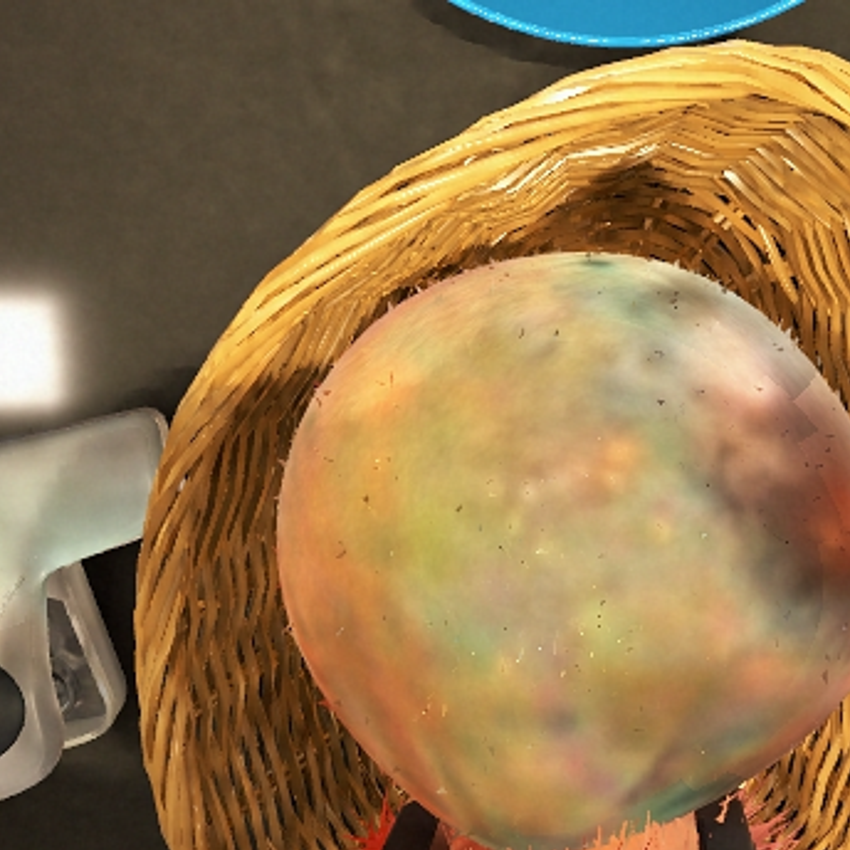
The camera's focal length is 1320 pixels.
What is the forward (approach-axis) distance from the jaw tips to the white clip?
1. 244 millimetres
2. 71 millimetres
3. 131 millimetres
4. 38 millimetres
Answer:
2.
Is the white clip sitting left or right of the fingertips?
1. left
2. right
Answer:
1.
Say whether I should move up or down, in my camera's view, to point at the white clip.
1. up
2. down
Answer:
1.
